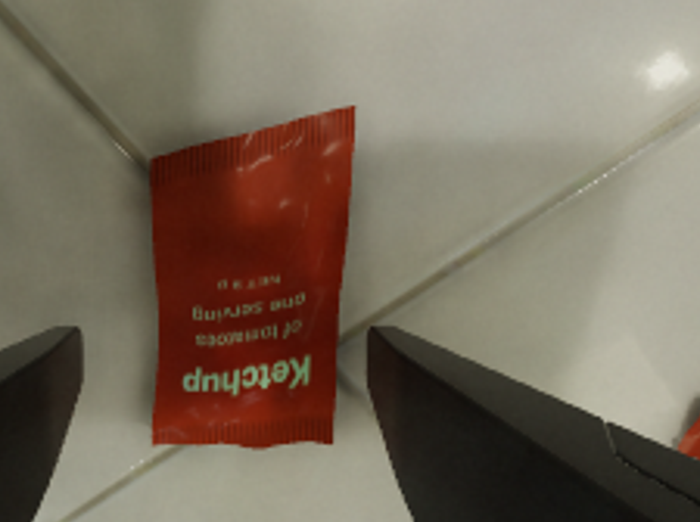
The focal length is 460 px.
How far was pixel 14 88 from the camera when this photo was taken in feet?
0.204

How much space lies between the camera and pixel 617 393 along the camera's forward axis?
5.00 inches

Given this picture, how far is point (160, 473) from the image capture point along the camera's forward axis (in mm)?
114

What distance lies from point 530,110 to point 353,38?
3.4 centimetres

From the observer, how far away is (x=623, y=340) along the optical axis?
11.9 cm

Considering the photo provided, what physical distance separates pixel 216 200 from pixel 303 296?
2.5 centimetres

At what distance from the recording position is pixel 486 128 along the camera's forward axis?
0.087 m

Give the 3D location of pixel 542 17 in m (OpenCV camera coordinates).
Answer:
(0.030, -0.043, 0.079)

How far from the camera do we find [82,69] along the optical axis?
6.4cm

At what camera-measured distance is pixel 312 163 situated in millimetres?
80

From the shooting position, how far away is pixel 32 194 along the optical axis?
73 mm

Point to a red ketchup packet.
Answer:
(216, 209)

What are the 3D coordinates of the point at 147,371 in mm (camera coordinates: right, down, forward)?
(-45, 21, 99)

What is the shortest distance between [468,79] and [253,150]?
1.54 inches
